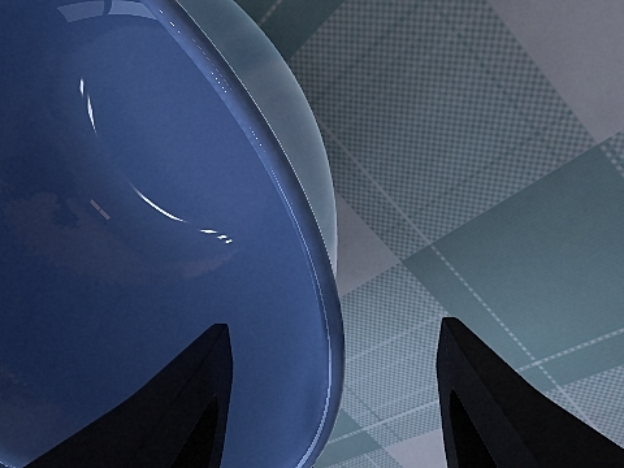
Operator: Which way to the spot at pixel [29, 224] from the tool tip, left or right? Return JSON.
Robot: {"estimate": "left"}
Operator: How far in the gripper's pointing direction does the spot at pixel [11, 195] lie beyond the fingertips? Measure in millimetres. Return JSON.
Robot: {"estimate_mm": 83}
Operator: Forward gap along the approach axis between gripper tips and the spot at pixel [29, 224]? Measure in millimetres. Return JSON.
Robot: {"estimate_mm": 81}
